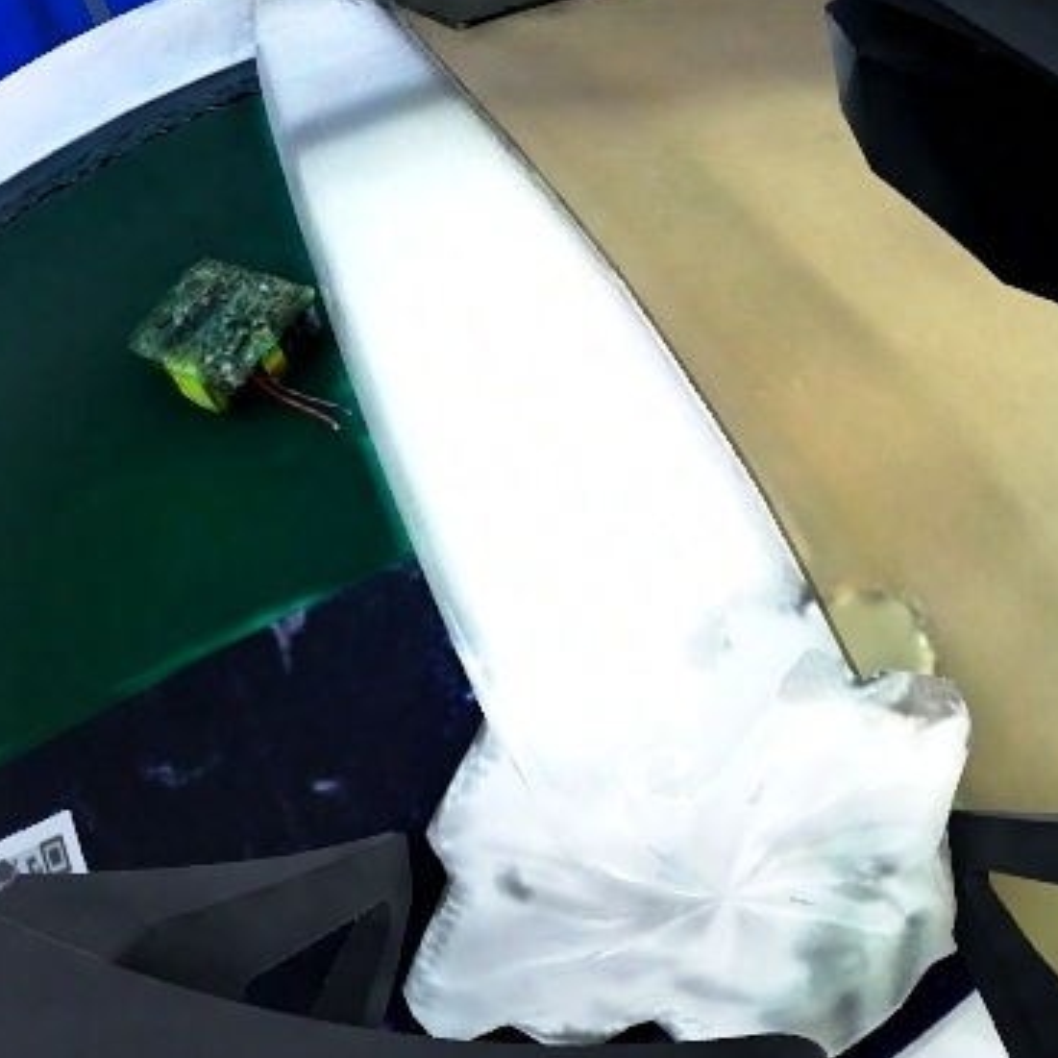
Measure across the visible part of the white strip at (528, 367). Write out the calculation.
Real size ≈ 6.7 cm
Opposite edges: (375, 445), (642, 311)
Size in pixels = √((642 - 375)² + (445 - 311)²) = 299 px
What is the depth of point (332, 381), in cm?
16.7
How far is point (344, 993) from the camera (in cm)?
7.9
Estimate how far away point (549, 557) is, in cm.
12.4
